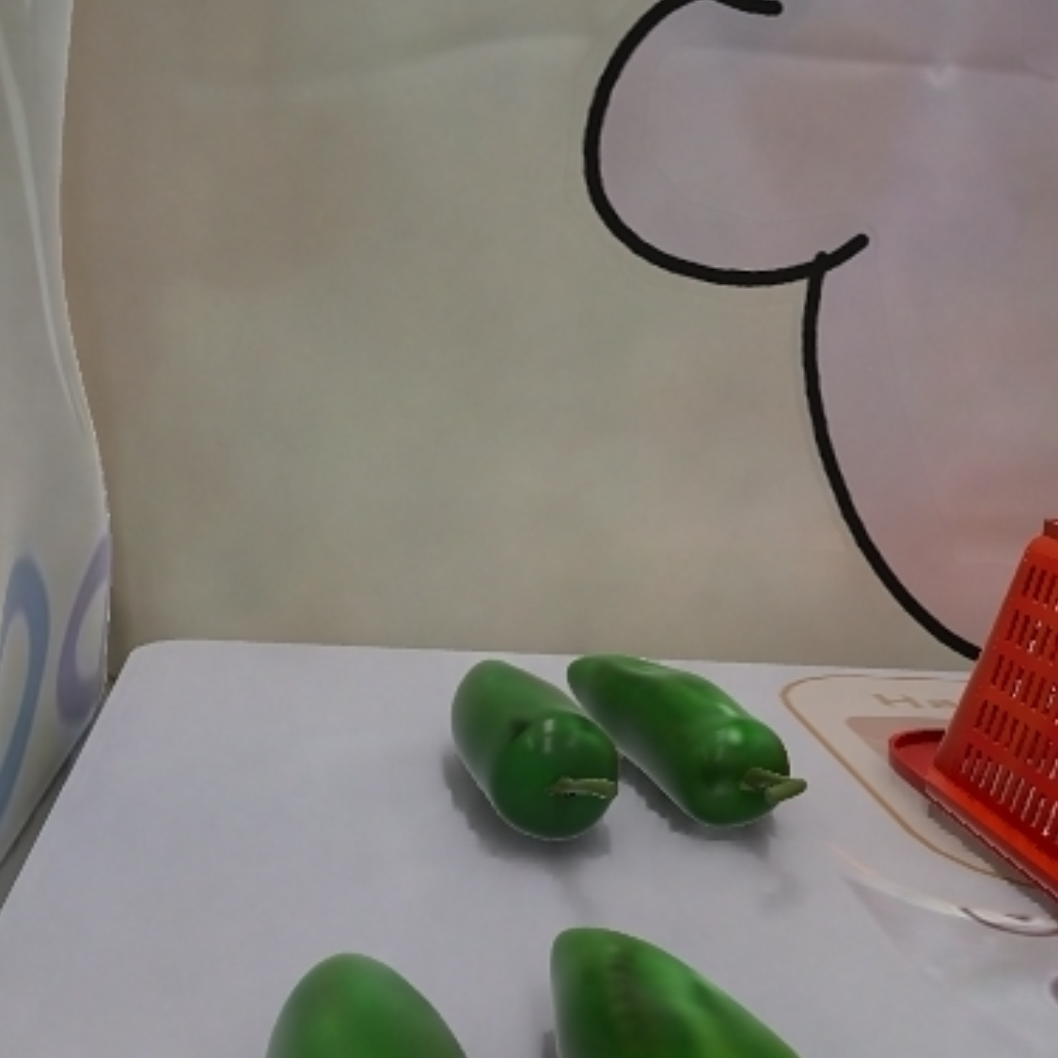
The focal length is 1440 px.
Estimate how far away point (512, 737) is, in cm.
43.6
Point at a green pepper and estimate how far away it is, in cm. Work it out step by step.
Position in the image: (531, 723)
Edges: (485, 793), (575, 704)
Size in the image = sqrt((575 - 485)^2 + (793 - 704)^2) = 127 px
Actual size ≈ 4.1 cm
Depth = focal length * actual size / size in the image = 1440 * 4.1 / 127 = 46.5 cm
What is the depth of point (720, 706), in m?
0.484
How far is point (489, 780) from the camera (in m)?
0.439
